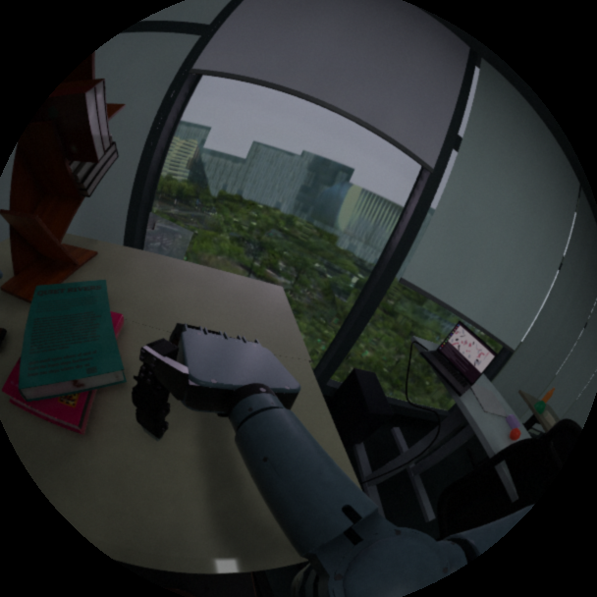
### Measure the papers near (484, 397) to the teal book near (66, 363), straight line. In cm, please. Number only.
134.0

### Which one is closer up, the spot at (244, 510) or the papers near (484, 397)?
spot at (244, 510)

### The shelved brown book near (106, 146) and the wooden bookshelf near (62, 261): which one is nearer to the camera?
shelved brown book

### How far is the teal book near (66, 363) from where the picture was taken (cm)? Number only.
15.7

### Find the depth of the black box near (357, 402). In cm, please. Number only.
112.4

